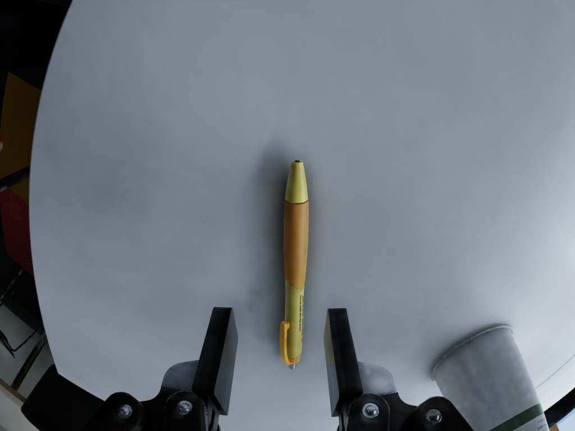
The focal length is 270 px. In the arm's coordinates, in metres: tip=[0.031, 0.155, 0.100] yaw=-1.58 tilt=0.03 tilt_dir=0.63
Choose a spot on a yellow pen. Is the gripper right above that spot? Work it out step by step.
Yellow pen: at (299, 244)
Going straight down, the gripper lands at: (282, 273)
Error right in the picture ~ 0.008 m
Error up in the picture ~ 0.024 m
Picture right, in the arm's axes = (cos(yaw), sin(yaw)) = (cos(-1.58), sin(-1.58)) = (-0.009, -1.000)
Picture up, in the arm's axes = (-sin(yaw), cos(yaw)) = (1.000, -0.009)
Move = error right * picture right + error up * picture up = 0.008 * (-0.009, -1.000) + 0.024 * (1.000, -0.009) = (0.024, -0.008) m
Target = tip + move = (0.031, 0.155) + (0.024, -0.008) = (0.055, 0.147) m
Distance to move = sqrt(0.024**2 + (-0.008)**2) = 0.025 m
Lined up (within 0.02 m)? 0.025 >= 0.02, so no
